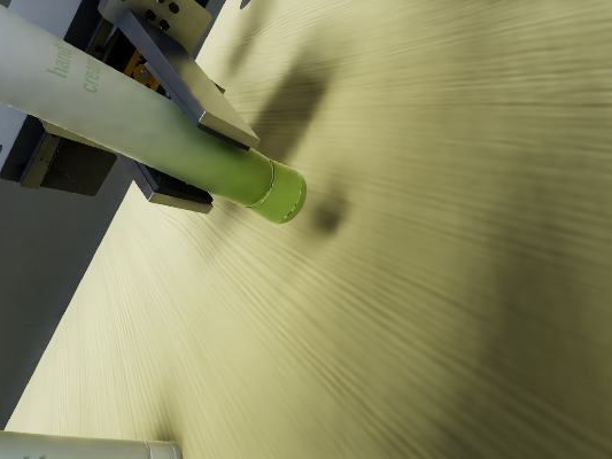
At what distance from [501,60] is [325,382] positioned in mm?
158

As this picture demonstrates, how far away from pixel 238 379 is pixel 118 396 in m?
0.184

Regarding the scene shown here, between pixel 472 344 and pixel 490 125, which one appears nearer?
pixel 472 344

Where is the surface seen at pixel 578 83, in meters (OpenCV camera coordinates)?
(0.095, -0.051, 0.118)

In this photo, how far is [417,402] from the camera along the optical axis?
11.8 centimetres

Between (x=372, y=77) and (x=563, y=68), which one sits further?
(x=372, y=77)

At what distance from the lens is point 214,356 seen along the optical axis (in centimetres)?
22.2

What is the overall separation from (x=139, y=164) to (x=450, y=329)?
122 mm

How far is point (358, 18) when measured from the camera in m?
0.251

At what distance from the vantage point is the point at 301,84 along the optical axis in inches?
11.01

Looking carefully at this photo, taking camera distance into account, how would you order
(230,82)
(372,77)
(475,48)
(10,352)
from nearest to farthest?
(475,48) → (372,77) → (230,82) → (10,352)

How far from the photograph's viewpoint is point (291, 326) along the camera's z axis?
17.9 cm

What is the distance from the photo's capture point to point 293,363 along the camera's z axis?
16.8 centimetres

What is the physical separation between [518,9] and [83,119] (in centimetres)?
17.5

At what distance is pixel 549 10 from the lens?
0.137m

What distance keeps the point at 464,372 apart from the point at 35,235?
68.5 centimetres

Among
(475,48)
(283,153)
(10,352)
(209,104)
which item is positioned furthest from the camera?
(10,352)

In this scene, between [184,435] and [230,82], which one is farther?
[230,82]

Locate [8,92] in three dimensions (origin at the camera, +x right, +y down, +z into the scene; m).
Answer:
(-0.068, -0.031, 0.080)

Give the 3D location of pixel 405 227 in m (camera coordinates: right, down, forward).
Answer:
(0.044, -0.001, 0.149)

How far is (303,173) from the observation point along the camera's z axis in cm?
22.6

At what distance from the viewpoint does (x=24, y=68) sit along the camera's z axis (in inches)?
3.28

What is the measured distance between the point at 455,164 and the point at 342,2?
0.212 meters
